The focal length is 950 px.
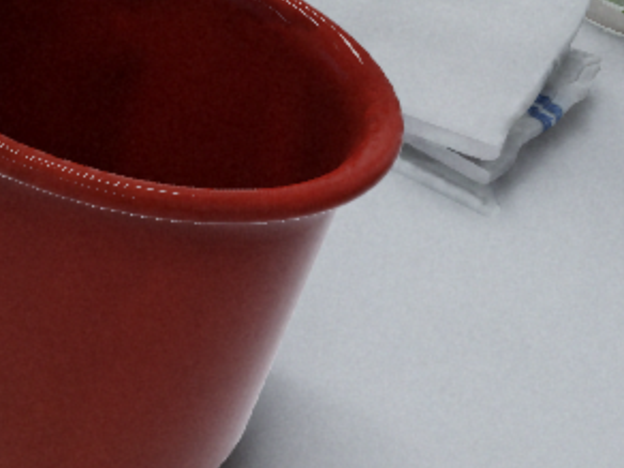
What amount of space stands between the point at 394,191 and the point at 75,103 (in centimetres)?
13.1

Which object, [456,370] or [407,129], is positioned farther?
[407,129]

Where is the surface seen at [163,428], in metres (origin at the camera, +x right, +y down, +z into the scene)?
(-0.025, 0.033, 0.160)

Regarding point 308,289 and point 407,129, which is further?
point 407,129

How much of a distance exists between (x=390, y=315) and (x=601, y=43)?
12.17 inches

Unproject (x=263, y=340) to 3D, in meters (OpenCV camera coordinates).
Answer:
(-0.008, 0.018, 0.164)

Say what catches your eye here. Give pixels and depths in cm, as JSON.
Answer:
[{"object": "red cup", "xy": [13, 234], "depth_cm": 13.2}]

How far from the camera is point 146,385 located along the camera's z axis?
151mm

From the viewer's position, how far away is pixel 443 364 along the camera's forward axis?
0.246 m

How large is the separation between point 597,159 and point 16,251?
296 millimetres

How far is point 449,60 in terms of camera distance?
1.159ft

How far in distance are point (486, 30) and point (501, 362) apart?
17.8cm

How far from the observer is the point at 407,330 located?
25.3 centimetres

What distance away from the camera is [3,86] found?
19.3 centimetres

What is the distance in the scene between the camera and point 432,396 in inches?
9.26

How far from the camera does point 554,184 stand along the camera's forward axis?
0.350 metres

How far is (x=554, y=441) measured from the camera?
9.31 inches
